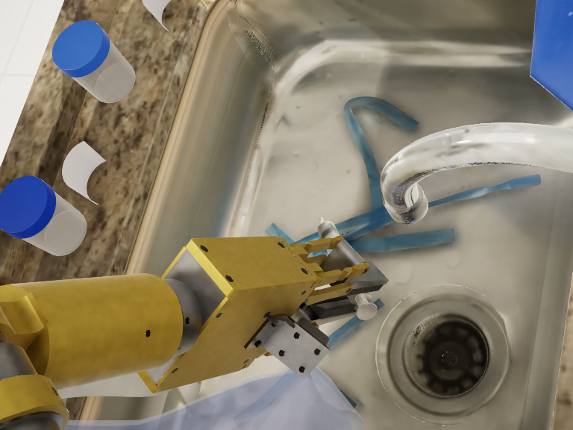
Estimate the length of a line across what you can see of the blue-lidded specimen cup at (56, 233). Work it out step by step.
Real size ≈ 3.9 cm
Edge pixels: (45, 250), (74, 208)
Size in the image = sqrt((74 - 45)^2 + (250 - 208)^2) = 51 px
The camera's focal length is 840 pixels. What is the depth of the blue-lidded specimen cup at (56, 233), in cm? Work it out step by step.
Distance from the camera = focal length * real size / size in the image = 840 * 3.9 / 51 = 64.2 cm
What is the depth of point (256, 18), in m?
0.78
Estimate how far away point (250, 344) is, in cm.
51.0
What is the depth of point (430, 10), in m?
0.73
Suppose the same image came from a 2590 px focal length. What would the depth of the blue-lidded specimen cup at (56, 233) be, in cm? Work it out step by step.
Distance from the camera = focal length * real size / size in the image = 2590 * 3.9 / 51 = 198.1 cm
